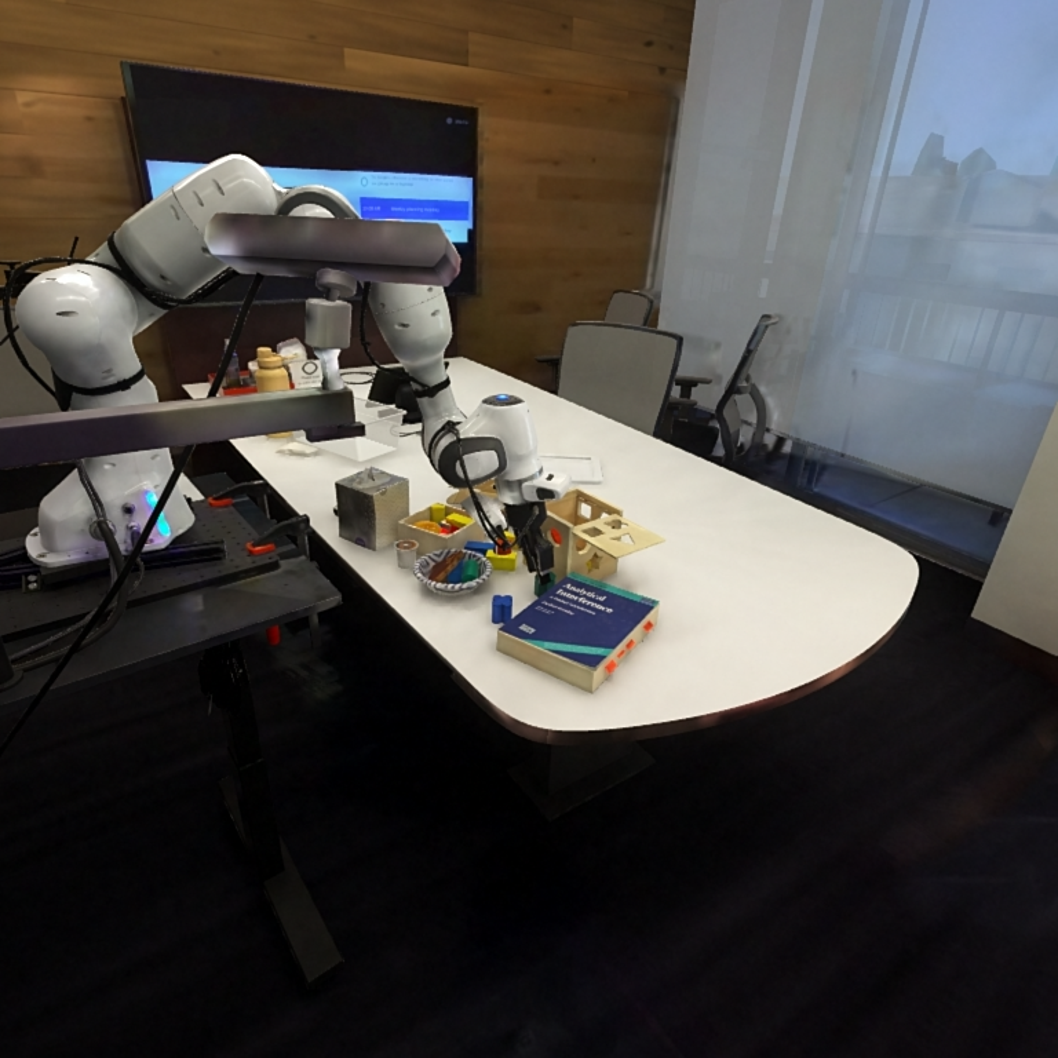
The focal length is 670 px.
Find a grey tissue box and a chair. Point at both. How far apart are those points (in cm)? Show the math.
Grey tissue box: at (386, 493), depth: about 139.9 cm
Chair: at (679, 436), depth: about 303.8 cm
Offset in the image plane: about 104.0 cm
Depth offset = 303.8 - 139.9 = 163.9 cm
Total distance = sqrt(offset in the image plane^2 + depth offset^2) = sqrt(104.0^2 + 163.9^2) = 194.1 cm
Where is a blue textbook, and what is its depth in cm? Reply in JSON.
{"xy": [583, 610], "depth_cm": 116.4}
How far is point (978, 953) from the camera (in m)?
1.454
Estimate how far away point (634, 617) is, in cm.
114.9
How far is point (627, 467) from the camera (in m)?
1.929
